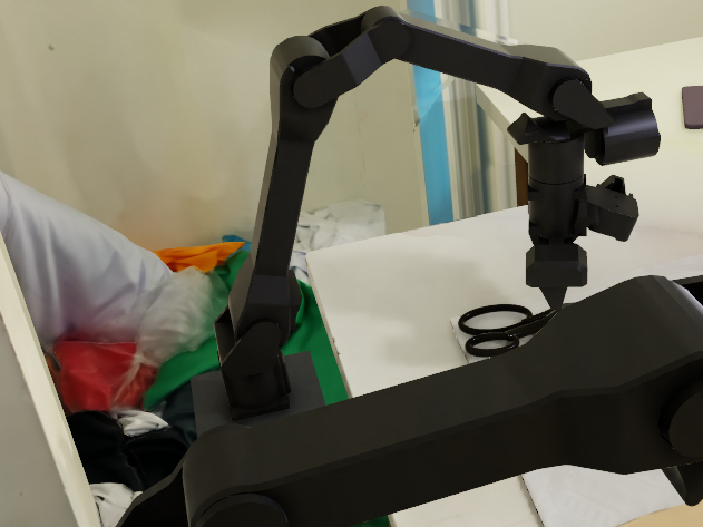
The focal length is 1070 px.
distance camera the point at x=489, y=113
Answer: 181.2 cm.
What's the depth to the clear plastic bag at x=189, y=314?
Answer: 245.2 cm.
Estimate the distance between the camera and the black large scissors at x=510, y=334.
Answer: 118.2 cm.
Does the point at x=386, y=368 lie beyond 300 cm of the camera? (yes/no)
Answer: No.
